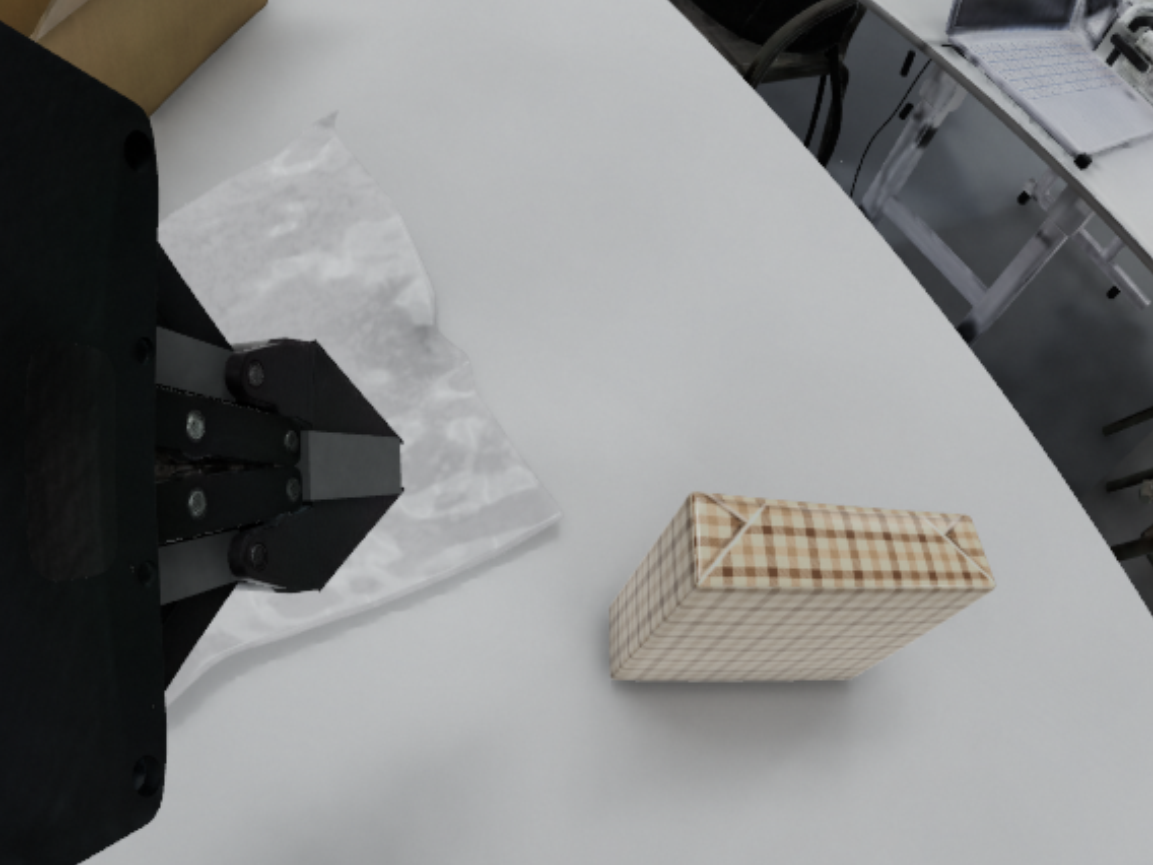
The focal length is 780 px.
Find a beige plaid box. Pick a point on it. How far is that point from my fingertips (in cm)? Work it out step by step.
Where the fingertips would meet: at (345, 467), depth ~ 16.1 cm
Beige plaid box: at (772, 591), depth ~ 21.5 cm
Ahead = object depth - fingertip depth = 21.5 - 16.1 = 5.4 cm
Right of the fingertips ~ 9.9 cm
Down from the fingertips ~ 3.8 cm
Total distance = sqrt(ahead**2 + right**2 + down**2) = sqrt(5.4**2 + 9.9**2 + 3.8**2) = 11.9 cm
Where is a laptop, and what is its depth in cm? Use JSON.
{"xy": [1009, 3], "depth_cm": 90.8}
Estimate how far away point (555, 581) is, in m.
0.304
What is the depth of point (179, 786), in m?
0.220
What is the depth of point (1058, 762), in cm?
32.2
